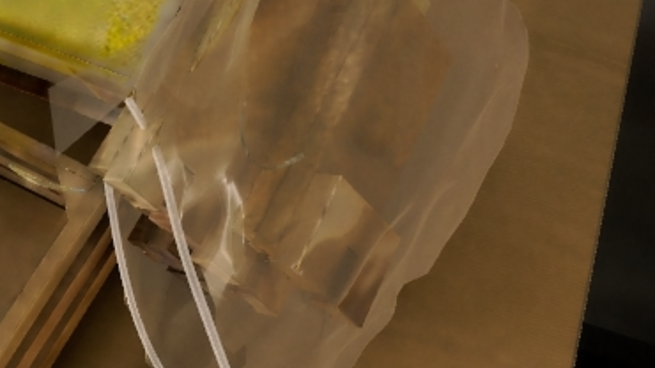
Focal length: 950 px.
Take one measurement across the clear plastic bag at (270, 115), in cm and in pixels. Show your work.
Actual span ≈ 13.2 cm
Edge pixels: (167, 23), (433, 261)
Span in the image = √((433 - 167)² + (261 - 23)²) = 357 px
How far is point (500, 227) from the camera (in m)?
0.394
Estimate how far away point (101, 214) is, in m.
0.332
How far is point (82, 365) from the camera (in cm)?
35.7
